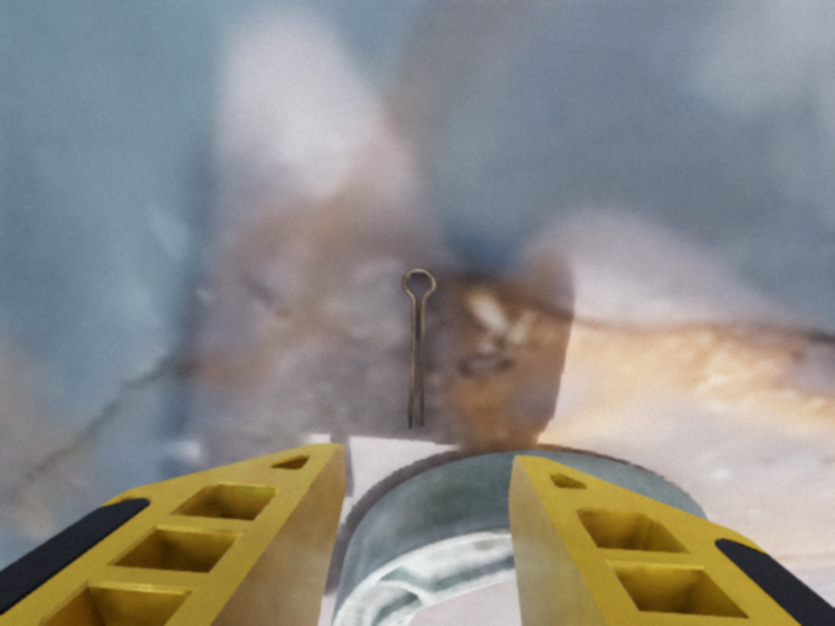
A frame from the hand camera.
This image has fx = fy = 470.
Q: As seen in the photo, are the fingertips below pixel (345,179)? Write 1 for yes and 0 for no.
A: 1.
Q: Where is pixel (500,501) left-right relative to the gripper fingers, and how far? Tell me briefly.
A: Around 1.8 cm to the right.
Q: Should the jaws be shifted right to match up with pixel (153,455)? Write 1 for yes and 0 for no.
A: 0
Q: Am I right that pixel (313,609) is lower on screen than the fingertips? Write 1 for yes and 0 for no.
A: 1.
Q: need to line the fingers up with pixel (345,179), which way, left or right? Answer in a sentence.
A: For pixel (345,179), it's left.
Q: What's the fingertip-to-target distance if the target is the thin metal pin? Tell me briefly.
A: 3.1 cm from the fingertips.
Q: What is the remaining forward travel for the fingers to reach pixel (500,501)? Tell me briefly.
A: 1.5 cm or so.
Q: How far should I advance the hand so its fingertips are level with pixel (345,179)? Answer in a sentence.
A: I'd say 3.3 cm.
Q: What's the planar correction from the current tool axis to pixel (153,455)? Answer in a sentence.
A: Move 8.4 cm to the left and 3.3 cm down.
